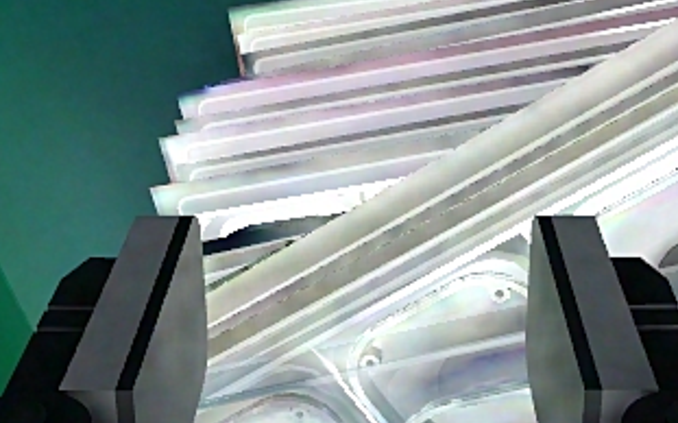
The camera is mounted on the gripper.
| the point at column 164, row 369 depth (from camera) | 127 millimetres |
| the point at column 572, row 363 depth (from camera) | 118 millimetres |
| the point at column 666, row 258 depth (from camera) | 193 millimetres |
